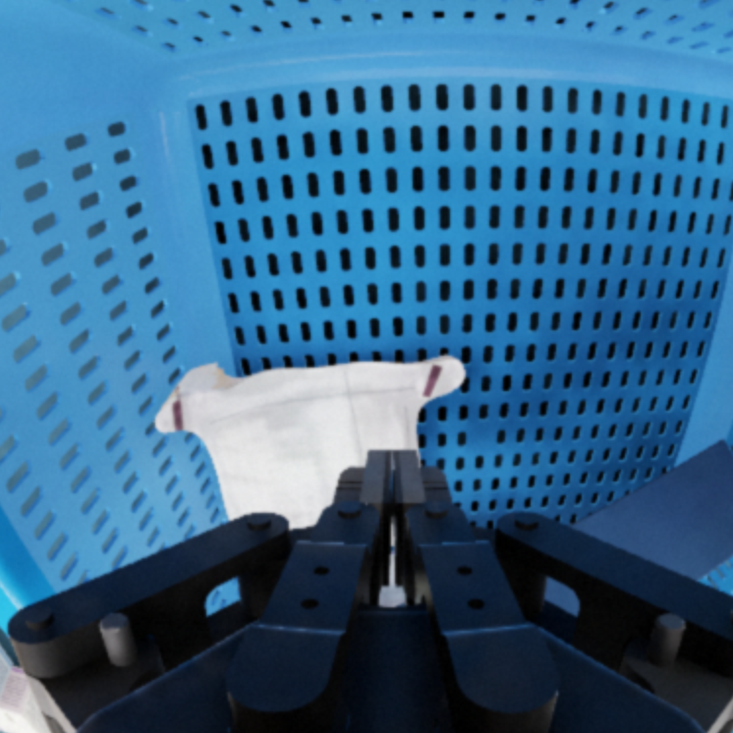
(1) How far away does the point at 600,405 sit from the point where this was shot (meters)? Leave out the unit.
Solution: 0.203
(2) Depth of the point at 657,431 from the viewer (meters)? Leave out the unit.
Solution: 0.204
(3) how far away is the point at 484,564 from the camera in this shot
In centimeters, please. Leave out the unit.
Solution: 8.5
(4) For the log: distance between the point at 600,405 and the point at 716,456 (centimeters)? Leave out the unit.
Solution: 4.9
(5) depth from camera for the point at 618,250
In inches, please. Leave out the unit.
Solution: 6.6
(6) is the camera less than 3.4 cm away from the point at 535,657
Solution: No
